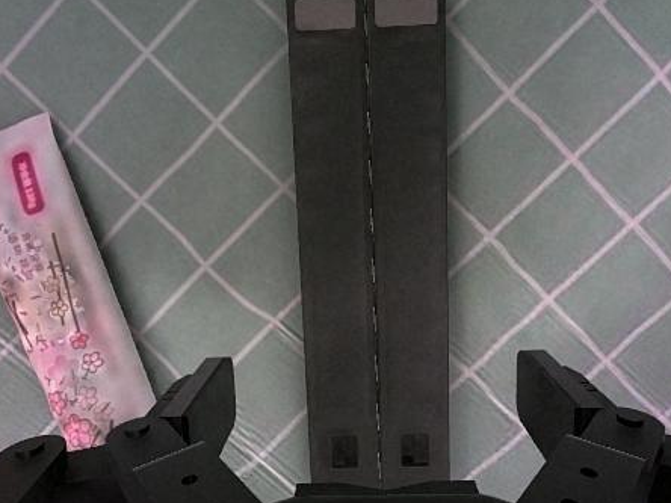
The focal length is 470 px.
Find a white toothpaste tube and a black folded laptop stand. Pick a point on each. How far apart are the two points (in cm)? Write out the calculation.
White toothpaste tube: at (92, 363), depth ≈ 18.8 cm
Black folded laptop stand: at (333, 126), depth ≈ 18.1 cm
Difference across the image ≈ 13.4 cm
Depth difference = 18.8 - 18.1 = 0.7 cm
Total distance = sqrt(difference across the image^2 + depth difference^2) = sqrt(13.4^2 + 0.7^2) = 13.4 cm
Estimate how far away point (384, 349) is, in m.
0.193
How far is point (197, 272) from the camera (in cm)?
20.5
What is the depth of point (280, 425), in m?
0.211
